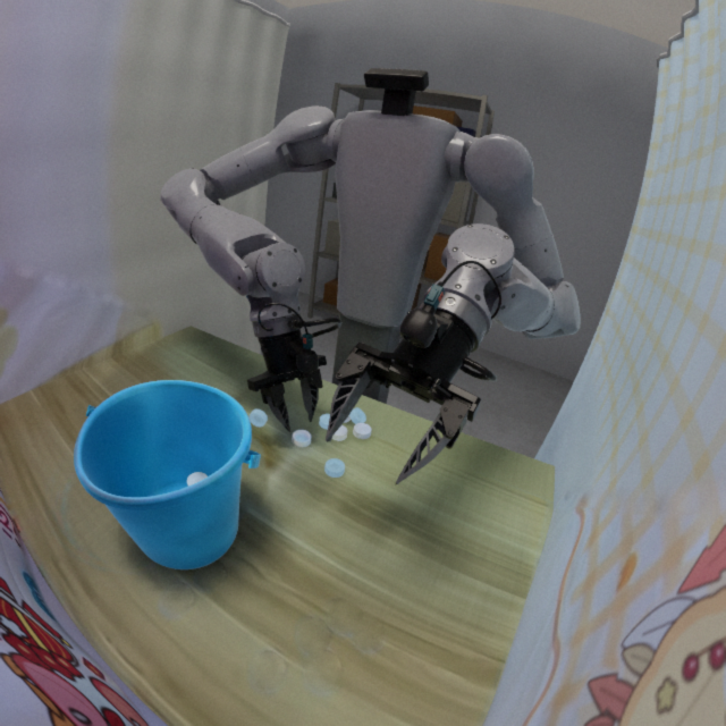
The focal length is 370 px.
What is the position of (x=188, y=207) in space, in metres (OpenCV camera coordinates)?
(-0.321, -0.288, 0.593)

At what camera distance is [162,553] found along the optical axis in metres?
0.35

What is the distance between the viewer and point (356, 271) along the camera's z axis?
0.71 meters

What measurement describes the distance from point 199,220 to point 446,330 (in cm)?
47.9

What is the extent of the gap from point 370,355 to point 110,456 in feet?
1.14

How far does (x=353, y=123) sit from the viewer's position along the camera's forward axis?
0.58 meters

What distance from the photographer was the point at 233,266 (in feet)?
1.67

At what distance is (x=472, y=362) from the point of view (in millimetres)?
364

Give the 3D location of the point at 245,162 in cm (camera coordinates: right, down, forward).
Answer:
(-23.1, -39.4, 63.4)

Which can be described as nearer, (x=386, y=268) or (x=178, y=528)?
(x=178, y=528)

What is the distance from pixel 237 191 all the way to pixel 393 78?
1.241ft

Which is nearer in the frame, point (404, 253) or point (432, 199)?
point (432, 199)

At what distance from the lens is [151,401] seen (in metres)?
0.43

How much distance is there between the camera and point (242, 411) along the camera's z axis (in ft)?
1.34

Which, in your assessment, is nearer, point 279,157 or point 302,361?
point 302,361

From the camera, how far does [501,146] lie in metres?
0.49

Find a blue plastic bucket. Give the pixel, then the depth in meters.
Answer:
(180, 437), 0.469 meters

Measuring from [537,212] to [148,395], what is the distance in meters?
0.66
